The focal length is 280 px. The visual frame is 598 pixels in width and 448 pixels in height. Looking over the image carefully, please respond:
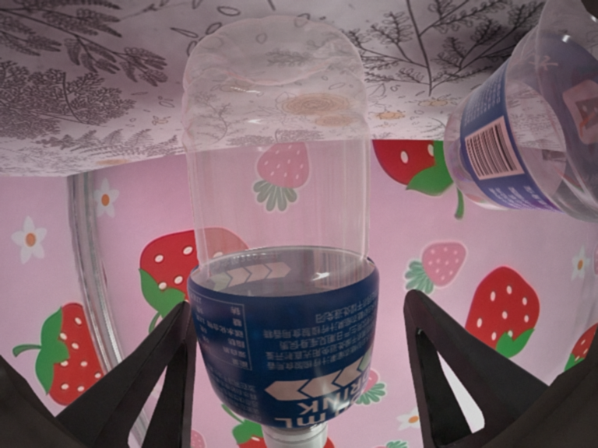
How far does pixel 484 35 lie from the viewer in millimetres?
60

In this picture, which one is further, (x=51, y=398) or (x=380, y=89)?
(x=51, y=398)

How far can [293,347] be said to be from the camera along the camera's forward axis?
0.064m

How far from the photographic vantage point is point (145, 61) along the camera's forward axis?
7.4 cm

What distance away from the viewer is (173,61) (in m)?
0.079

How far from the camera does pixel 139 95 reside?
0.102 metres

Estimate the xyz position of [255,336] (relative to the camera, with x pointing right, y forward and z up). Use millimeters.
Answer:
(-11, 64, -28)

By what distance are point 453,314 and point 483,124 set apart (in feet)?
1.157

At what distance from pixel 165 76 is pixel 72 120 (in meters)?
0.073

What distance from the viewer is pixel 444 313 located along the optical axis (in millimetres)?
81

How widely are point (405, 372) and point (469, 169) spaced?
1.215ft

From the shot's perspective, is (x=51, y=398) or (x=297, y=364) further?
(x=51, y=398)

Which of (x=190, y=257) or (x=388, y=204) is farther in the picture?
(x=190, y=257)

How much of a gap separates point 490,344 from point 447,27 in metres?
0.461

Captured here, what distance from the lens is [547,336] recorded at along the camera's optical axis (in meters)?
0.333

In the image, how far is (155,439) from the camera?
0.229 ft

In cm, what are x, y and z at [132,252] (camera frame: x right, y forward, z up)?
(-24.9, 36.3, -4.3)

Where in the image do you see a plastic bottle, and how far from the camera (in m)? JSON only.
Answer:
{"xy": [253, 243], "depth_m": 0.067}
